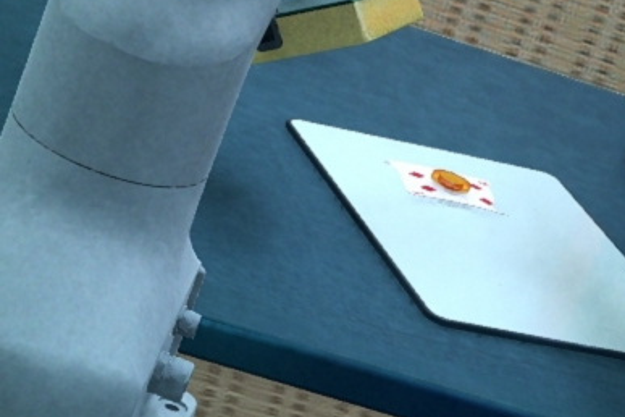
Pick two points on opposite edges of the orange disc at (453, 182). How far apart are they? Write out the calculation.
Physical size ≈ 2.9 cm
Edges: (433, 172), (469, 190)
Apparent size = √((469 − 433)² + (190 − 172)²) = 40 px
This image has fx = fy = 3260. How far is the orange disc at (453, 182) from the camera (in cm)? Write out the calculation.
Depth = focal length × physical size / apparent size = 3260 × 2.9 / 40 = 236.3 cm
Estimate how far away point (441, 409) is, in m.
1.984
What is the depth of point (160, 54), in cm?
165.3
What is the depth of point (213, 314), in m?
1.954
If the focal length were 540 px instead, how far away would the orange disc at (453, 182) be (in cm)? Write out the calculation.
Depth = focal length × physical size / apparent size = 540 × 2.9 / 40 = 39.1 cm
